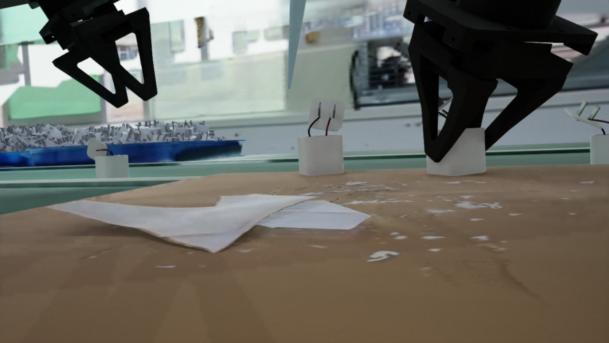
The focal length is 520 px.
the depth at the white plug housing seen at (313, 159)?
410 mm
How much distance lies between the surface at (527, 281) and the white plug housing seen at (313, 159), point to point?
298 mm
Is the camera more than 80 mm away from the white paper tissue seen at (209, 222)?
yep
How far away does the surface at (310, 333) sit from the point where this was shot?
95 mm
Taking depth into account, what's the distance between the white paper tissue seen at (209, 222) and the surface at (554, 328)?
130 mm
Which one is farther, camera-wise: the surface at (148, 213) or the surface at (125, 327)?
the surface at (148, 213)
